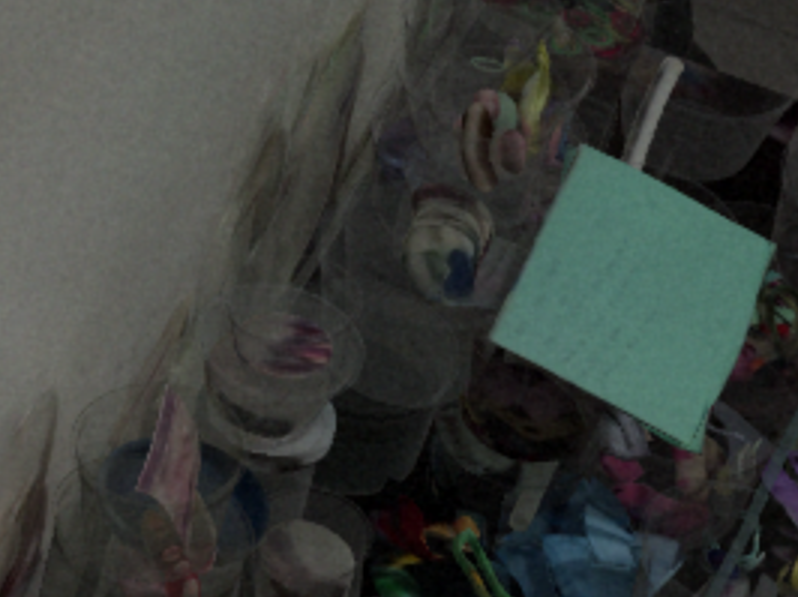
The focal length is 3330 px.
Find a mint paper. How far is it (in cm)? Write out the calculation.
Position in the image: (664, 328)
Edge pixels: (528, 252), (743, 343)
Apparent span = √((743 − 528)² + (343 − 252)²) = 233 px
Real span ≈ 15.4 cm
Depth = focal length × real span / apparent span = 3330 × 15.4 / 233 = 220.1 cm
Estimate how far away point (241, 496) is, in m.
2.089
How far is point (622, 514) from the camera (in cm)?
226.7
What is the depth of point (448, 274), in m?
2.188
